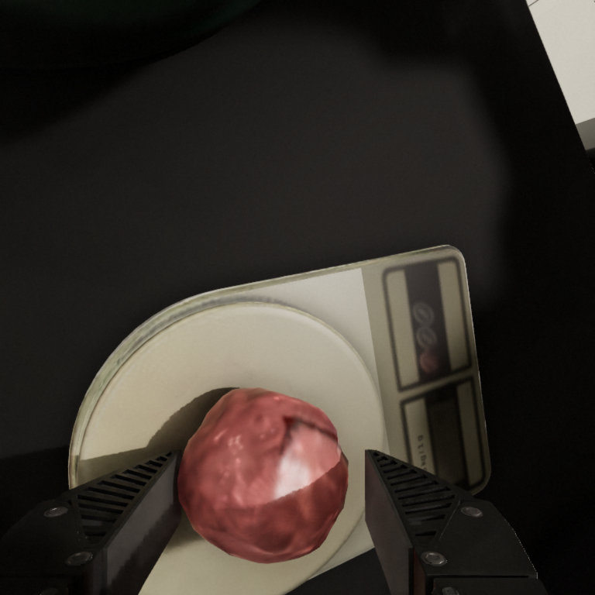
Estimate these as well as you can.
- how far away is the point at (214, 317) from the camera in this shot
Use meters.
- 0.184 meters.
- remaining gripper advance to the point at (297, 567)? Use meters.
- 0.030 meters.
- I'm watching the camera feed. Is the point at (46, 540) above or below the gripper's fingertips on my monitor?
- Below.
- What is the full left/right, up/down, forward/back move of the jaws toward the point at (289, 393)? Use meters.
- Right by 0.005 meters, up by 0.028 meters and forward by 0.024 meters.
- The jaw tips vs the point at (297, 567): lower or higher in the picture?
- Higher.
